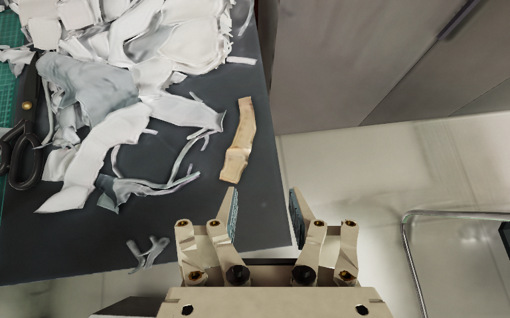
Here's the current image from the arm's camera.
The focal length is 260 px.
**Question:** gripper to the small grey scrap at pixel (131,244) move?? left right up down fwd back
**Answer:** 174 millimetres to the left, 121 millimetres down, 100 millimetres forward.

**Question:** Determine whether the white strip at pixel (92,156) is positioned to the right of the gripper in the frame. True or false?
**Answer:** False.

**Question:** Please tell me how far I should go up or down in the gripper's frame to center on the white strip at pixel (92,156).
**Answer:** 18 millimetres down.

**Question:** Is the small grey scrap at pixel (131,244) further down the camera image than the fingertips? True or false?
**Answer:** True.

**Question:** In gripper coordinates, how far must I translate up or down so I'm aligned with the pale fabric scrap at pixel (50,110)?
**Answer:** 43 millimetres up.

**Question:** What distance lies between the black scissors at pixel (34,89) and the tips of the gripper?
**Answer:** Approx. 433 millimetres.

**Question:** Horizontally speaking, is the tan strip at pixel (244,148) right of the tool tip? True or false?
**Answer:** False.

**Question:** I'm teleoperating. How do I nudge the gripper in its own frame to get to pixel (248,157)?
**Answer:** 16 millimetres to the left, 23 millimetres down, 178 millimetres forward.

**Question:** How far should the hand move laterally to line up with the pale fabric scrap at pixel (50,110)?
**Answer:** 325 millimetres to the left.

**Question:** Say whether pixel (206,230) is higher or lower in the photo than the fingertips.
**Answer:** Lower.

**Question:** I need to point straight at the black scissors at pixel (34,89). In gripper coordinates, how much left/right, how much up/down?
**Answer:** 359 millimetres to the left, 74 millimetres up.

